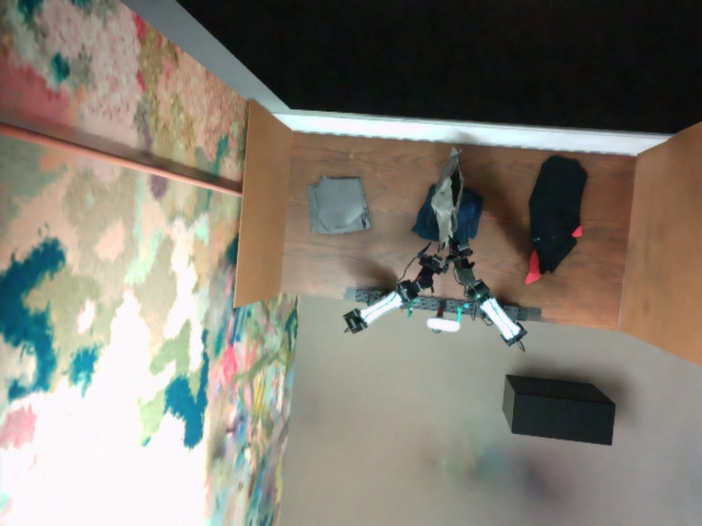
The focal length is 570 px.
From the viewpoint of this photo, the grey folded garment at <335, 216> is 9 feet away.
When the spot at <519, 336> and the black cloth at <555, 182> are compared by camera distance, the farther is the black cloth at <555, 182>.
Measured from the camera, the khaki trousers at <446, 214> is 8 feet away.
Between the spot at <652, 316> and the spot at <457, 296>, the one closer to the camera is the spot at <652, 316>.
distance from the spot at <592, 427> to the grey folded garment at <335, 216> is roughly 6 feet
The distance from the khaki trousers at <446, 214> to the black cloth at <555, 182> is 2 feet.
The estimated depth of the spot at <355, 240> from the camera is 9 feet.
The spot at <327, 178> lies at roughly 9 feet from the camera.
